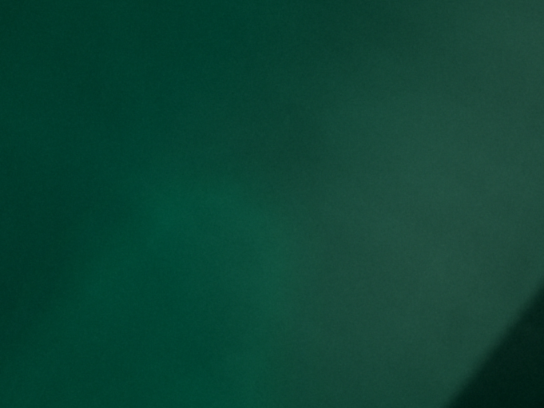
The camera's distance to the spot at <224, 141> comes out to 11.8 in.
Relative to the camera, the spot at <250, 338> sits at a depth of 12.7 in.
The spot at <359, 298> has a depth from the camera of 11.8 in.
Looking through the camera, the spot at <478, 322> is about 11.2 in away.
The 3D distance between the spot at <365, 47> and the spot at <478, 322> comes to 3.5 in.
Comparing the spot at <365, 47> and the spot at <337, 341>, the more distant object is the spot at <337, 341>.
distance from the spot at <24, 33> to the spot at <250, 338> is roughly 5.0 in
